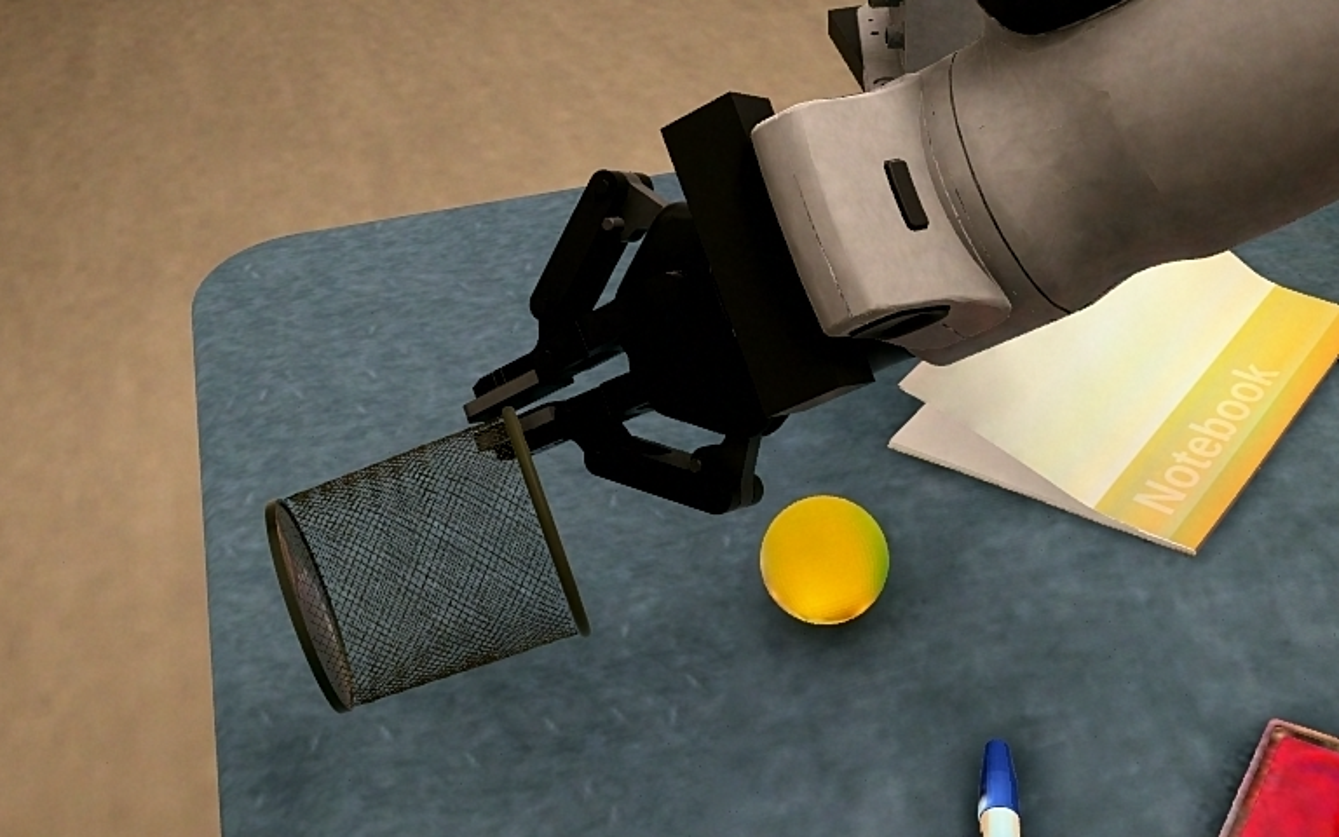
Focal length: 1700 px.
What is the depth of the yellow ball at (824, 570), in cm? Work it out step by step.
True size ≈ 5.1 cm
Endpoints: (824, 495), (824, 623)
Size in pixels = 623 - 495 = 128 px
Depth = focal length × true size / size in pixels = 1700 × 5.1 / 128 = 67.7 cm
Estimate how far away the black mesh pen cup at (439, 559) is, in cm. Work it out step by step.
True size ≈ 9.4 cm
Endpoints: (289, 612), (554, 519)
Size in pixels = √((554 - 289)² + (612 - 519)²) = 281 px
Depth = focal length × true size / size in pixels = 1700 × 9.4 / 281 = 56.9 cm
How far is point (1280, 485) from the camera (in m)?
0.742
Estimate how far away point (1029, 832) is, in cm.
59.9
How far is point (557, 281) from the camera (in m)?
0.596
